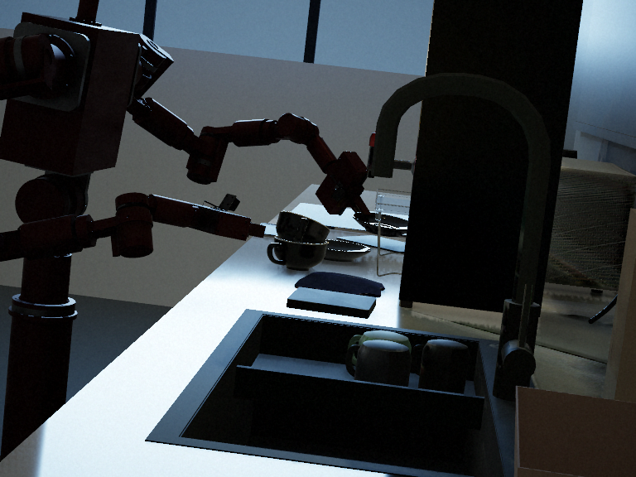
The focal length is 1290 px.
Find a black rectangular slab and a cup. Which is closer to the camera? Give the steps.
Black rectangular slab: pixel (363, 309), depth ≈ 211.2 cm
Cup: pixel (295, 223), depth ≈ 248.3 cm
Comparison: 211.2 < 248.3
Closer to the camera: black rectangular slab
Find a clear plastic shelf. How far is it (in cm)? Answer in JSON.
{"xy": [383, 205], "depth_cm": 252.8}
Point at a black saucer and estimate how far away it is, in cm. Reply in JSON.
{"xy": [346, 249], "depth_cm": 277.2}
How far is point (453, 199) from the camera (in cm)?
221.8
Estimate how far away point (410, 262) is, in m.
2.238
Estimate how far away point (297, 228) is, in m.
2.480
